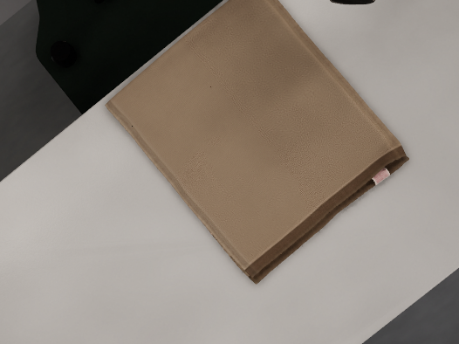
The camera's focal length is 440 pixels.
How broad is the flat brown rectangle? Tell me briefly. 13.1in or so.
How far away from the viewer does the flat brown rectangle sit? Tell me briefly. It's about 28.9in away.
